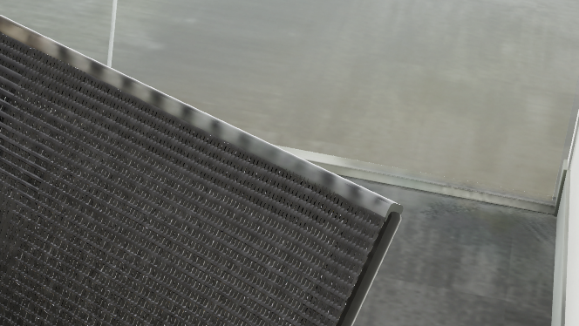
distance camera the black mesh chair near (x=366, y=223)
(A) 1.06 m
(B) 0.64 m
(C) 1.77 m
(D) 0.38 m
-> (A)
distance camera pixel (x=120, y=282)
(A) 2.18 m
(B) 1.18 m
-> (B)
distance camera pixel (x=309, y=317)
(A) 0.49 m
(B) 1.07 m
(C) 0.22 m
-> (B)
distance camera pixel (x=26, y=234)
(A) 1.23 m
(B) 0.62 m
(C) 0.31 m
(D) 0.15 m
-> (A)
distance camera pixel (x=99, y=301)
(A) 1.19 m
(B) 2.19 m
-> (A)
